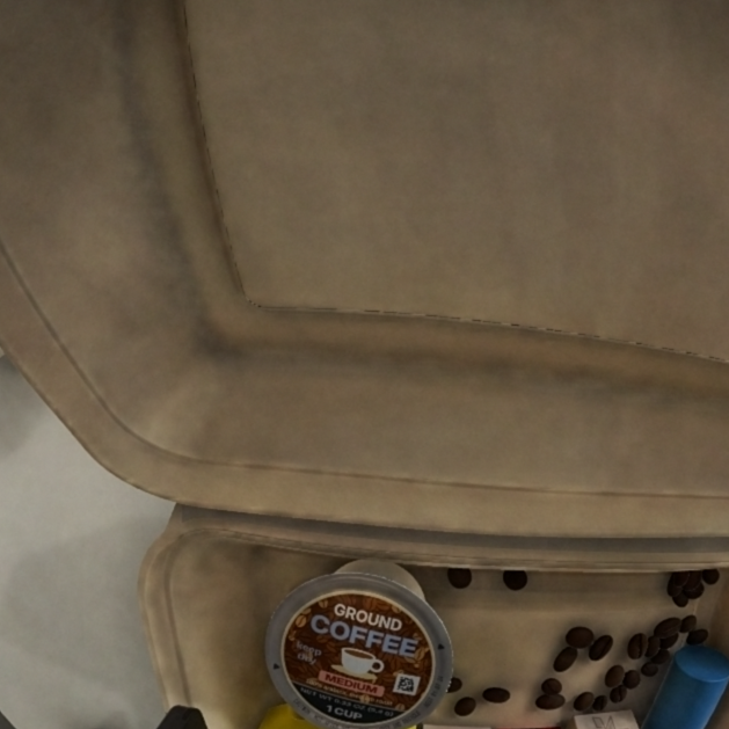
Estimate the true distance between the surface at x=128, y=220 and the coffee pod at x=333, y=627. Answer in cm. -> 9.9 centimeters
Estimate the true distance between the blue block at x=685, y=712 and the surface at x=132, y=609. Answer in cm. -> 24.5 centimeters
Estimate the true distance between the surface at x=13, y=260 and the surface at x=469, y=220. Answer in cm. -> 7.4 centimeters
Estimate the true distance between the surface at x=177, y=208 and the surface at x=443, y=634. Answer in cm. -> 11.0 centimeters
I want to know how far the coffee pod at x=333, y=627 is from the camera. Answer in cm. -> 9.0 centimeters
